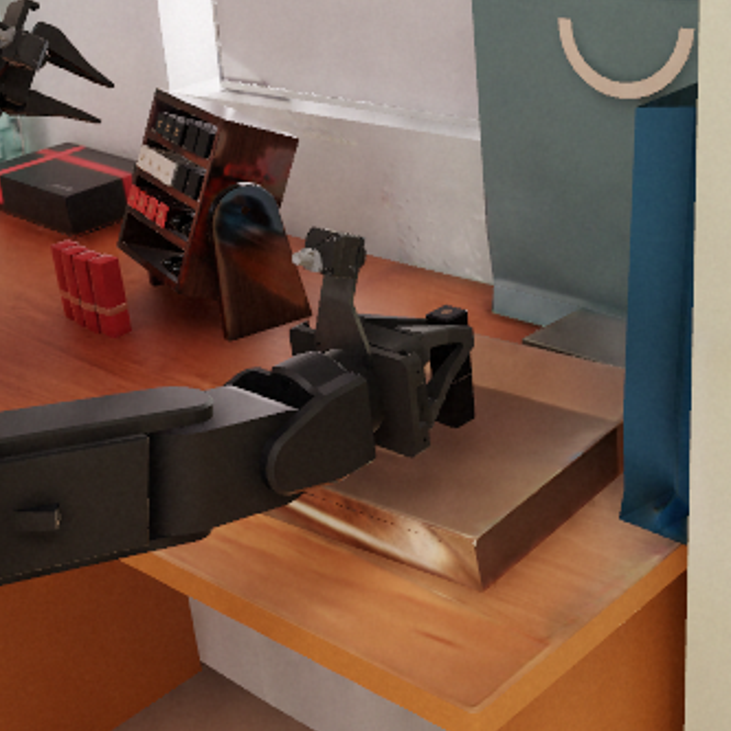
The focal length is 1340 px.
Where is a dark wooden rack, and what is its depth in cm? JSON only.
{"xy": [253, 156], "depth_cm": 119.1}
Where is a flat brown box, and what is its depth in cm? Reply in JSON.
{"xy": [350, 523], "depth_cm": 89.5}
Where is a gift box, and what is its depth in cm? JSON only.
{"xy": [66, 200], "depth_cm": 151.4}
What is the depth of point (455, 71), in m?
1.259
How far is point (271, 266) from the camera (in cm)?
122.3
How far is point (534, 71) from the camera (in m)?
1.093
